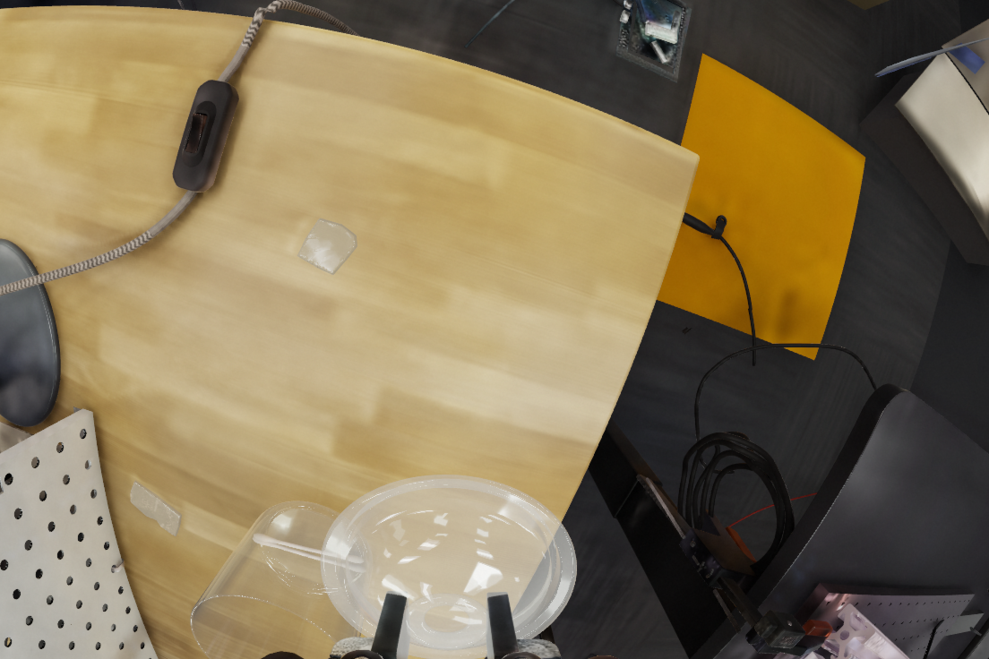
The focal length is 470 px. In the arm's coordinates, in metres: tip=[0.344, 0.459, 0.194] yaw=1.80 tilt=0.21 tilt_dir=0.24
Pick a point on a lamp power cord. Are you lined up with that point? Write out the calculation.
Lamp power cord: at (119, 250)
Going straight down, the gripper lands at: (451, 453)
Gap right in the image ~ -0.195 m
Gap up in the image ~ 0.124 m
Image right, in the arm's axes = (cos(yaw), sin(yaw)) = (cos(1.80), sin(1.80)) = (-0.227, 0.974)
Image up, in the arm's axes = (-sin(yaw), cos(yaw)) = (-0.974, -0.227)
Move = gap right * image right + gap up * image up = -0.195 * (-0.227, 0.974) + 0.124 * (-0.974, -0.227) = (-0.077, -0.218) m
New position = tip + move = (0.344, 0.459) + (-0.077, -0.218) = (0.267, 0.241) m
Distance to move = sqrt((-0.077)**2 + (-0.218)**2) = 0.231 m
Lined up (within 0.02 m)? 0.231 >= 0.02, so no
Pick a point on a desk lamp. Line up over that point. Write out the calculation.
Desk lamp: at (15, 359)
Going straight down, the gripper lands at: (451, 453)
Gap right in the image ~ -0.338 m
Gap up in the image ~ 0.047 m
Image right, in the arm's axes = (cos(yaw), sin(yaw)) = (cos(1.80), sin(1.80)) = (-0.227, 0.974)
Image up, in the arm's axes = (-sin(yaw), cos(yaw)) = (-0.974, -0.227)
Move = gap right * image right + gap up * image up = -0.338 * (-0.227, 0.974) + 0.047 * (-0.974, -0.227) = (0.031, -0.340) m
New position = tip + move = (0.344, 0.459) + (0.031, -0.340) = (0.375, 0.119) m
Distance to move = sqrt(0.031**2 + (-0.340)**2) = 0.341 m
Lined up already (within 0.02 m)? 0.341 >= 0.02, so no
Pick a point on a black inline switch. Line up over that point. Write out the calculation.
Black inline switch: at (202, 168)
Going straight down, the gripper lands at: (451, 453)
Gap right in the image ~ -0.134 m
Gap up in the image ~ 0.165 m
Image right, in the arm's axes = (cos(yaw), sin(yaw)) = (cos(1.80), sin(1.80)) = (-0.227, 0.974)
Image up, in the arm's axes = (-sin(yaw), cos(yaw)) = (-0.974, -0.227)
Move = gap right * image right + gap up * image up = -0.134 * (-0.227, 0.974) + 0.165 * (-0.974, -0.227) = (-0.130, -0.168) m
New position = tip + move = (0.344, 0.459) + (-0.130, -0.168) = (0.214, 0.291) m
Distance to move = sqrt((-0.130)**2 + (-0.168)**2) = 0.212 m
Lined up already (within 0.02 m)? 0.212 >= 0.02, so no
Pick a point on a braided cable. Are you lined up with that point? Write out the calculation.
Braided cable: at (325, 15)
Going straight down, the gripper lands at: (451, 453)
Gap right in the image ~ -0.085 m
Gap up in the image ~ 0.278 m
Image right, in the arm's axes = (cos(yaw), sin(yaw)) = (cos(1.80), sin(1.80)) = (-0.227, 0.974)
Image up, in the arm's axes = (-sin(yaw), cos(yaw)) = (-0.974, -0.227)
Move = gap right * image right + gap up * image up = -0.085 * (-0.227, 0.974) + 0.278 * (-0.974, -0.227) = (-0.251, -0.146) m
New position = tip + move = (0.344, 0.459) + (-0.251, -0.146) = (0.093, 0.313) m
Distance to move = sqrt((-0.251)**2 + (-0.146)**2) = 0.290 m
Lined up (within 0.02 m)? 0.290 >= 0.02, so no
